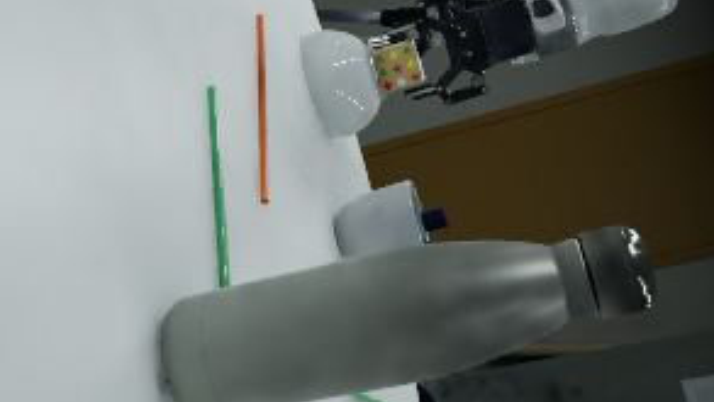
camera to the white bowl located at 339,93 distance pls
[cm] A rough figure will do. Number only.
103

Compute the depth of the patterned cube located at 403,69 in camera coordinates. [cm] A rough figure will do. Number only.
106

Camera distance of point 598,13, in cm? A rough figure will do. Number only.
101

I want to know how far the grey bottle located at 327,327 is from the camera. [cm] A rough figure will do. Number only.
42

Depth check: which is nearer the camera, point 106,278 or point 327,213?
point 106,278

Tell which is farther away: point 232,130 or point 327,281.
point 232,130

